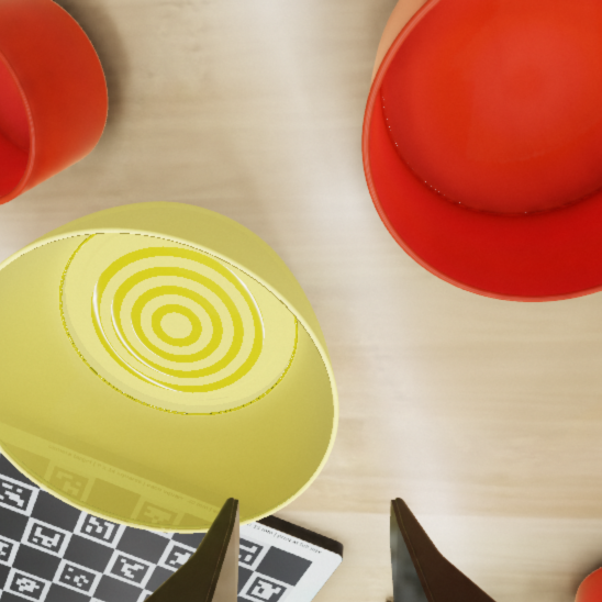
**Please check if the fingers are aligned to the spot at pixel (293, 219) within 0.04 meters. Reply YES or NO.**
NO

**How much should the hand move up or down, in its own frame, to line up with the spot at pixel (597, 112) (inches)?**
3.9 inches up

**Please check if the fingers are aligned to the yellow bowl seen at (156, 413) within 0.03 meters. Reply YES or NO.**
NO

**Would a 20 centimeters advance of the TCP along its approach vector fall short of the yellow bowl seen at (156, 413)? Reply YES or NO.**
NO

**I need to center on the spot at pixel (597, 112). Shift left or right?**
right

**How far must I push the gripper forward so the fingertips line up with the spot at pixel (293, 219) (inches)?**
roughly 3.0 inches

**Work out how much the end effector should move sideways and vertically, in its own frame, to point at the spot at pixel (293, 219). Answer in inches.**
0.2 inches left, 2.6 inches up

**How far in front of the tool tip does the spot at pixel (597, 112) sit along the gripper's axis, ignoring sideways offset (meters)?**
roughly 0.050 meters

